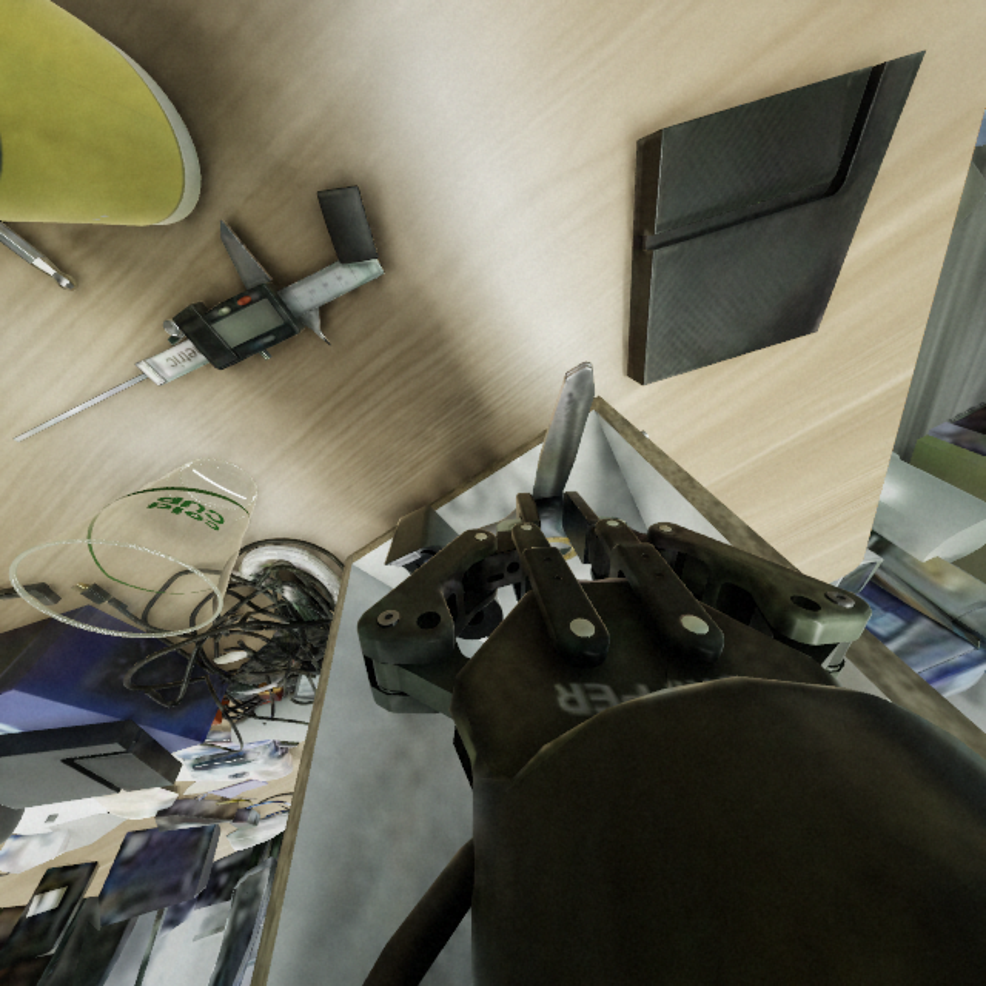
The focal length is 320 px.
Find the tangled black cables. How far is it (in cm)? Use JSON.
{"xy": [268, 664], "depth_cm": 39.6}
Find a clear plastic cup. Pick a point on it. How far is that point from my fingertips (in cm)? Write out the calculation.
Where the fingertips would meet: pixel (548, 508), depth ≈ 17.3 cm
Clear plastic cup: pixel (122, 566), depth ≈ 22.9 cm
Forward = object depth − fingertip depth = 22.9 − 17.3 = 5.6 cm
Right of the fingertips ≈ -29.2 cm
Down from the fingertips ≈ 4.4 cm
Distance = √(forward² + right² + down²) = √(5.6² + (-29.2)² + 4.4²) = 30.1 cm
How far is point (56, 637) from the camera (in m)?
0.308
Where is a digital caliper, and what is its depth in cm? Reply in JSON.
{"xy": [242, 336], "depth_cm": 20.6}
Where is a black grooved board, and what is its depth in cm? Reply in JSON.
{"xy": [764, 199], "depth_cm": 20.4}
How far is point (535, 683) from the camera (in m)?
0.067
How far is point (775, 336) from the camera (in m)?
0.263
